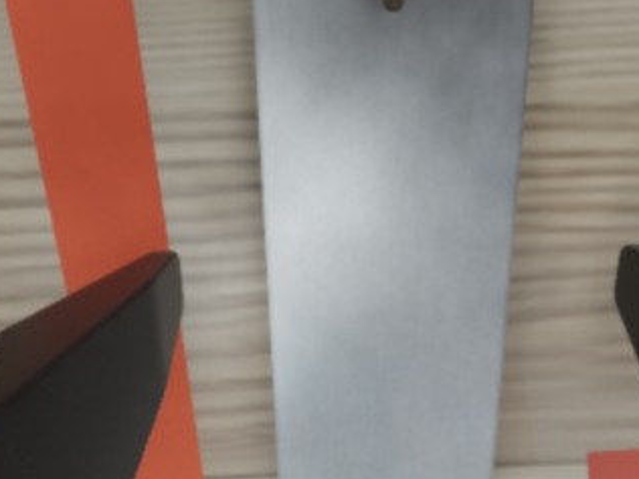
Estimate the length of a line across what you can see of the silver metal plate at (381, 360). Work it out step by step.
Physical span ≈ 4.4 cm
Edges: (261, 157), (521, 157)
Span in pixels = 521 − 261 = 260 px
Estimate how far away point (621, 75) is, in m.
0.113
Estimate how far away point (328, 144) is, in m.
0.112
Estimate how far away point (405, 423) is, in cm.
13.2
